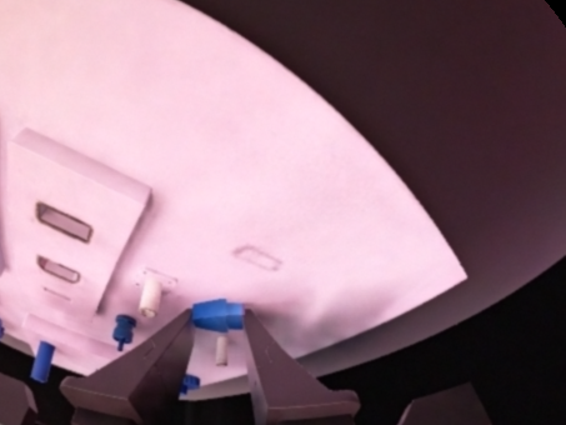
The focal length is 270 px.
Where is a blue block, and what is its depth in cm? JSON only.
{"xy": [223, 321], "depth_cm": 12.8}
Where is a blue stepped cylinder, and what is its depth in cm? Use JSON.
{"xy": [126, 323], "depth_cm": 15.0}
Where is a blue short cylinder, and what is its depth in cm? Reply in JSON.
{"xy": [43, 356], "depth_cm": 17.3}
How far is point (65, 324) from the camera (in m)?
0.18
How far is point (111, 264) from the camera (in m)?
0.10
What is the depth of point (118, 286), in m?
0.12
